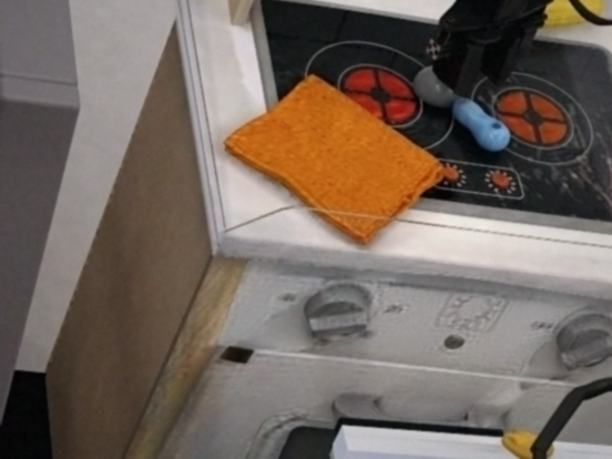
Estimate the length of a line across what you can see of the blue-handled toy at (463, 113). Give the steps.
Actual size ≈ 8.2 cm
Endpoints: (416, 75), (505, 146)
Size in pixels = sqrt((505 - 416)^2 + (146 - 75)^2) = 114 px
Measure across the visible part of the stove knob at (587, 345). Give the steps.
Actual size ≈ 3.2 cm
Endpoints: (579, 319), (594, 364)
Size in pixels = sqrt((594 - 579)^2 + (364 - 319)^2) = 47 px
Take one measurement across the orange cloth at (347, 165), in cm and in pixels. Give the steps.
Actual size ≈ 11.2 cm
Endpoints: (268, 111), (409, 207)
Size in pixels = sqrt((409 - 268)^2 + (207 - 111)^2) = 171 px
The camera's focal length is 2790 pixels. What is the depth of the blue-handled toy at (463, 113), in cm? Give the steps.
Distance from the camera = focal length * actual size / size in pixels = 2790 * 8.2 / 114 = 200.7 cm
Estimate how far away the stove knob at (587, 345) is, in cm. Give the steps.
Distance from the camera = focal length * actual size / size in pixels = 2790 * 3.2 / 47 = 190.0 cm
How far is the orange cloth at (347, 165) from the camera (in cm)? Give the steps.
Distance from the camera = focal length * actual size / size in pixels = 2790 * 11.2 / 171 = 182.7 cm
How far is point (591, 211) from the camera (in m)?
1.875
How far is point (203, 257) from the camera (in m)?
1.849
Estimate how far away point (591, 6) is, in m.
2.001
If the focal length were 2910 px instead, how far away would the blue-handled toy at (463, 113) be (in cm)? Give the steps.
Distance from the camera = focal length * actual size / size in pixels = 2910 * 8.2 / 114 = 209.3 cm
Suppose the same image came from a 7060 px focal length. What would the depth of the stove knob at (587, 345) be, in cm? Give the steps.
Distance from the camera = focal length * actual size / size in pixels = 7060 * 3.2 / 47 = 480.7 cm
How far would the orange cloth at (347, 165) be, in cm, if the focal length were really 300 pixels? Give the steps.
Distance from the camera = focal length * actual size / size in pixels = 300 * 11.2 / 171 = 19.6 cm
